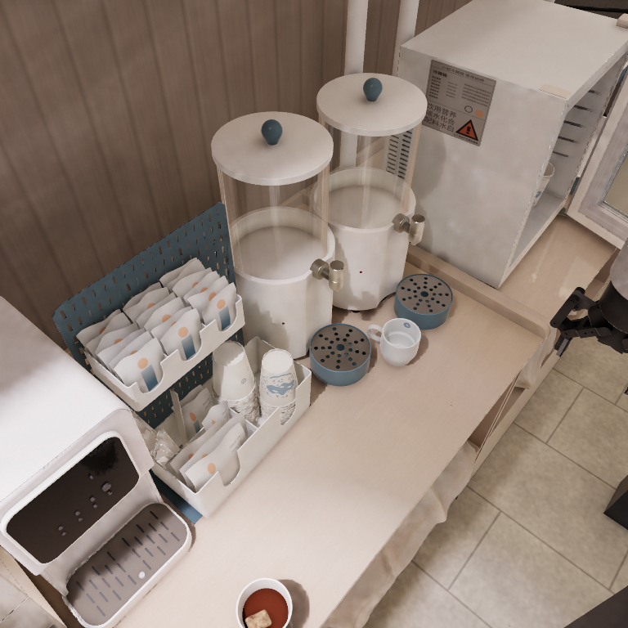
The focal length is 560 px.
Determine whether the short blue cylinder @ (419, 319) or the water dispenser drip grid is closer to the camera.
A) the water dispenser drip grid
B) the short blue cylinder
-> A) the water dispenser drip grid
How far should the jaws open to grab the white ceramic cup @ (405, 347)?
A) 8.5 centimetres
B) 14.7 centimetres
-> A) 8.5 centimetres
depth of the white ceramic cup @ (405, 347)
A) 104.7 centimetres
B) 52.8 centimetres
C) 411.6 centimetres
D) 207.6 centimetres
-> A) 104.7 centimetres
